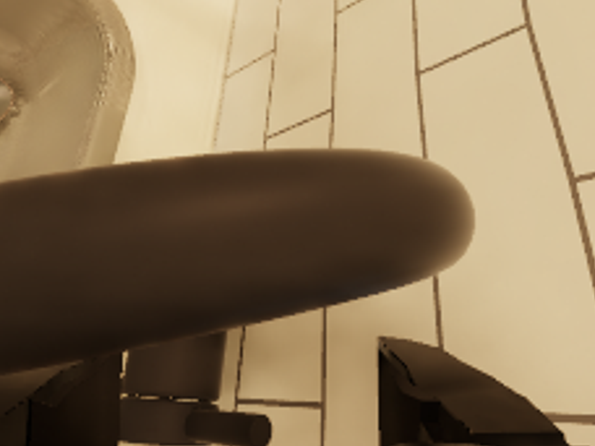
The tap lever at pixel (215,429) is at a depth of 5 inches.
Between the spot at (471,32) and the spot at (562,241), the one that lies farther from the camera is the spot at (471,32).
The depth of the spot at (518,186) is 5 inches.
